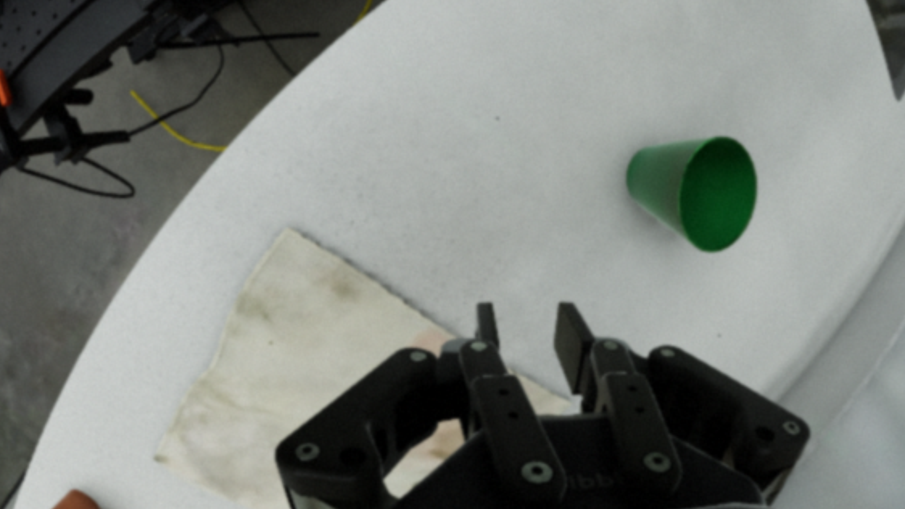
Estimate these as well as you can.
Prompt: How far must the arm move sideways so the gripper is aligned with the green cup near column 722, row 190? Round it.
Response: Right by 17 cm.

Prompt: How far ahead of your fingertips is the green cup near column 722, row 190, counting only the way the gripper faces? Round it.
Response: 12 cm.

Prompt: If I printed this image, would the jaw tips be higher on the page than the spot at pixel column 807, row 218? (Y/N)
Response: N.

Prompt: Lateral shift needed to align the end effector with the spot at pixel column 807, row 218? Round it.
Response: Right by 37 cm.

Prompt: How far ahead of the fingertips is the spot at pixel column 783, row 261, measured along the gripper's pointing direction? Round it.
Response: 21 cm.

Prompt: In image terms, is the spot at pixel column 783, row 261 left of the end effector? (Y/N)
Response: N.

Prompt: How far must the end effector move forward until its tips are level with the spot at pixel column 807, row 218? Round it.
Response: 21 cm.

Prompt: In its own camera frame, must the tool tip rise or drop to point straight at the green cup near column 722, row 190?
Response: Up.

